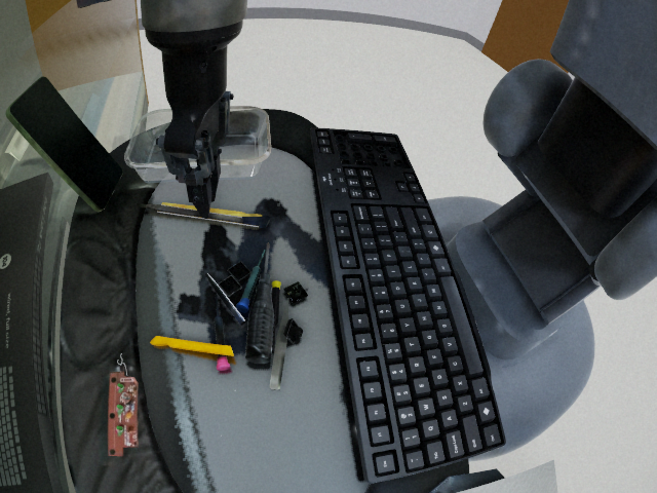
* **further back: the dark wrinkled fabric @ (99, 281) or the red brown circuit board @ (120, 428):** The dark wrinkled fabric.
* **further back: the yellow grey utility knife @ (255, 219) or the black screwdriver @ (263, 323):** The yellow grey utility knife.
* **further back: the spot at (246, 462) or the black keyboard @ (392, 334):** The black keyboard @ (392, 334).
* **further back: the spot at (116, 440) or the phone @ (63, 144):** The phone @ (63, 144).
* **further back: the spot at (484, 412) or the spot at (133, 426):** The spot at (484, 412).
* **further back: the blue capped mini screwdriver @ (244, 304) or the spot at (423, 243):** The spot at (423, 243).
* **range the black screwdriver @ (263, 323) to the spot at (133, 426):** 5.5 inches.
